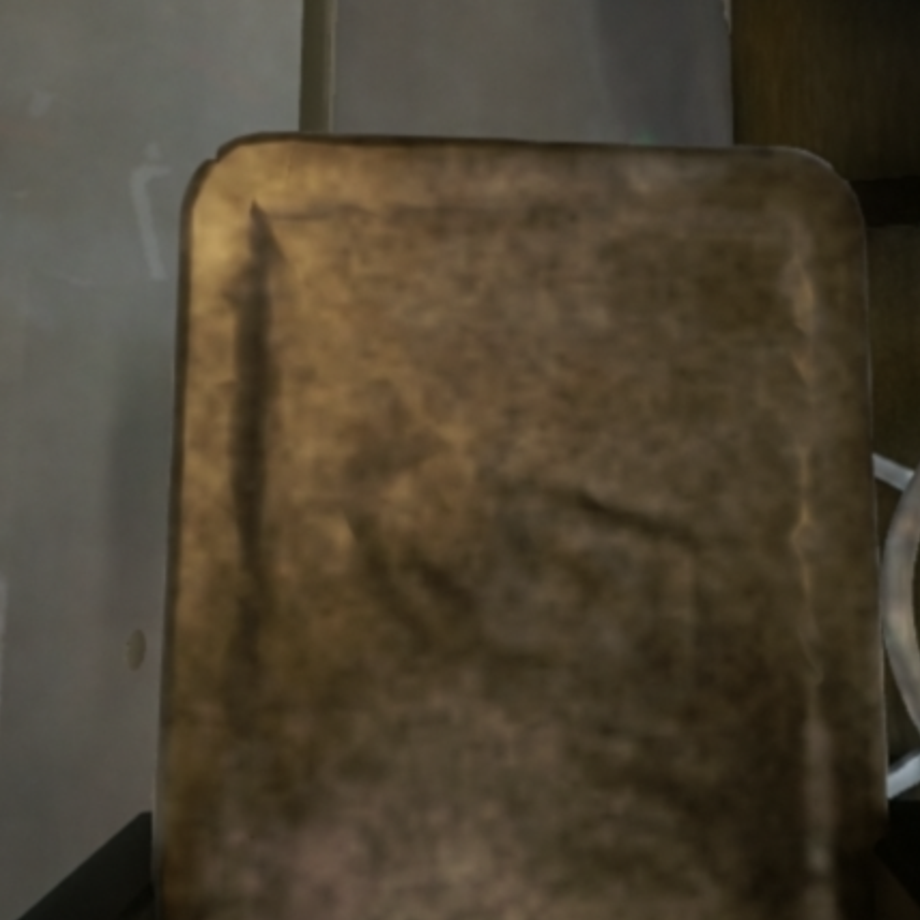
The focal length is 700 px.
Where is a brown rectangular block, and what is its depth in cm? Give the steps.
Location: (446, 366)
Opposite edges: (163, 597), (879, 597)
Apparent size = 879 - 163 = 716 px
True size ≈ 4.9 cm
Distance = focal length · true size / apparent size = 700 · 4.9 / 716 = 4.8 cm
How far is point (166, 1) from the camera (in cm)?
11.2
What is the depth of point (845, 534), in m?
0.050
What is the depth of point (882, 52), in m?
0.959
